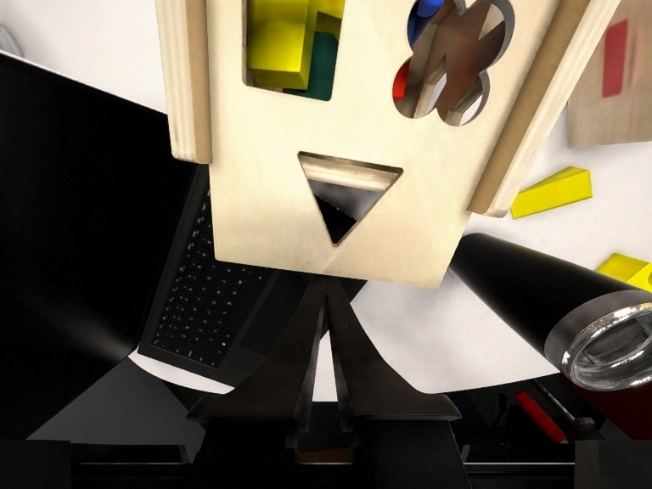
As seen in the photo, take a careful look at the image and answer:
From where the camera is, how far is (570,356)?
11.6 cm

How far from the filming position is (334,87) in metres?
0.075

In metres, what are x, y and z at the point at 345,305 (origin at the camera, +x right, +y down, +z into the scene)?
(0.009, 0.028, 0.090)

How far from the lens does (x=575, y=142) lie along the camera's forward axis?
0.629 feet

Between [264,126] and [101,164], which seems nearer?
[264,126]

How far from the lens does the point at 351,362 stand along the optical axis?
0.067 metres

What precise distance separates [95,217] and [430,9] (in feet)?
0.817

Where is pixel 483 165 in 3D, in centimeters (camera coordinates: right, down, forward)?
(7.0, -3.5, 8.5)

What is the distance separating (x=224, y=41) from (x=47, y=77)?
91 mm

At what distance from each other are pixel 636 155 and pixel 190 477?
0.427m

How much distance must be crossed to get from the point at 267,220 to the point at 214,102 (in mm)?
51

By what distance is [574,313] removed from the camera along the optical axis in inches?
4.64

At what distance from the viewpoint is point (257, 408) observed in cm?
4.8

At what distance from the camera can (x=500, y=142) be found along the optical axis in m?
0.080

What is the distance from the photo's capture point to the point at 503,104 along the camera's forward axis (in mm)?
77

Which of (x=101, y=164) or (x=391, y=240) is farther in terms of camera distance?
(x=101, y=164)
